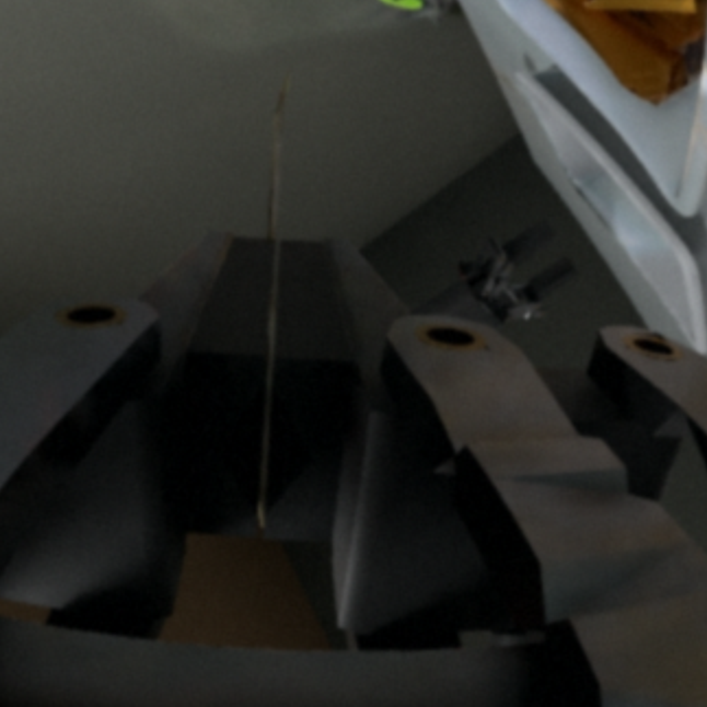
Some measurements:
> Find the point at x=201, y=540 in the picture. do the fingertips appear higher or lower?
higher
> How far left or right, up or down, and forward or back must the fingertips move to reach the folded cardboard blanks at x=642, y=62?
right: 21.6 centimeters / up: 7.9 centimeters / forward: 23.6 centimeters
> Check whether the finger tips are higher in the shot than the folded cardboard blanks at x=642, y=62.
no
